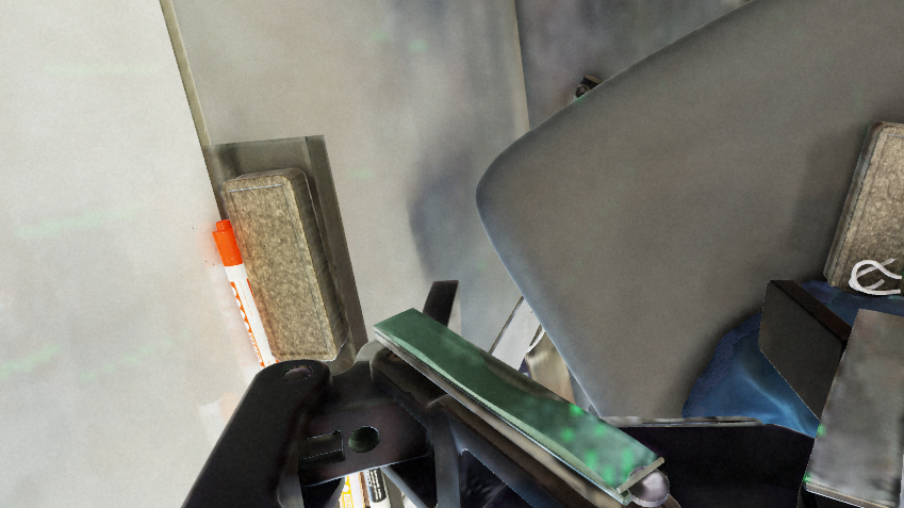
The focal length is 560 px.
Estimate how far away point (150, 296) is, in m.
0.32
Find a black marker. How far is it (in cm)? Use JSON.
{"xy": [373, 479], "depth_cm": 41.3}
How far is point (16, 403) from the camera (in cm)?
25.4
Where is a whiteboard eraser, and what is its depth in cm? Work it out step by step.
Position in the image: (290, 322)
Edge pixels: (248, 278), (327, 257)
Apparent span = sqrt((327 - 248)^2 + (278 - 257)^2) = 82 px
True span ≈ 5.2 cm
Distance = focal length * true span / apparent span = 560 * 5.2 / 82 = 35.5 cm
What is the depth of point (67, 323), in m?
0.28
